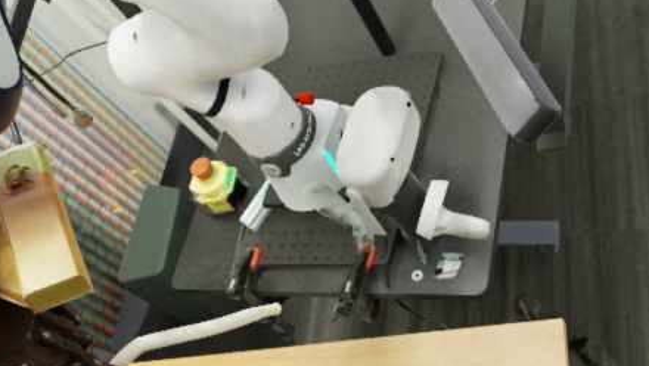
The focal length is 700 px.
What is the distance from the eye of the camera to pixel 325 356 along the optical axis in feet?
3.210

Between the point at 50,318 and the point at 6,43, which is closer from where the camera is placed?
the point at 6,43

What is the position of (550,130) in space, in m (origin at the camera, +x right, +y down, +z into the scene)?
(0.200, -0.047, 0.602)

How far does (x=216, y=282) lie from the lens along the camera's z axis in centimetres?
130.4

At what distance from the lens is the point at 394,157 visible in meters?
1.001

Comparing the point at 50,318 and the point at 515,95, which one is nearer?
the point at 515,95

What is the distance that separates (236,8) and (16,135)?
1.389 ft

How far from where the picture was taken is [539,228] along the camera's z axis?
5.672 ft

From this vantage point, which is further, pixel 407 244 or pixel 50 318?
pixel 407 244

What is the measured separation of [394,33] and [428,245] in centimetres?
52.0

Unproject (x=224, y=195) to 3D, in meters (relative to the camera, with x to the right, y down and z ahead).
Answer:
(-0.171, 0.027, 1.337)

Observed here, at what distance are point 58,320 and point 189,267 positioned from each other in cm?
74.5

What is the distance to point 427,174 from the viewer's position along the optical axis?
4.051 ft

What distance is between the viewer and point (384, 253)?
45.19 inches

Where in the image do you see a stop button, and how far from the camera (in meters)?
[211,191], 1.330 meters

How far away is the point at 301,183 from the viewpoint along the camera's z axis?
120.2 centimetres

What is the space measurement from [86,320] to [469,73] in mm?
1335

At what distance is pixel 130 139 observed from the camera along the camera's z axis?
7.755 feet
